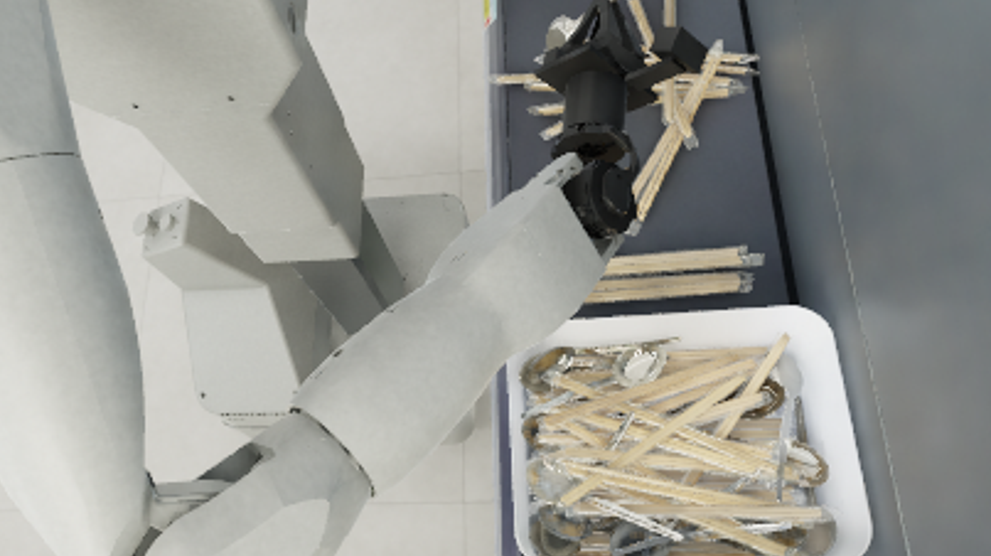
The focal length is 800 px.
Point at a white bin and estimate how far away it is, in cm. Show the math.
Position in the image: (832, 429)
Opposite edges: (511, 449), (852, 433)
Span in pixels = sqrt((852 - 511)^2 + (449 - 433)^2) = 341 px
Real span ≈ 32.0 cm
Distance = focal length * real span / span in pixels = 800 * 32.0 / 341 = 75.1 cm
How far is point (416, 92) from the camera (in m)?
2.101
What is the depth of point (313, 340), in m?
1.517
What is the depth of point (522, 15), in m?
1.073
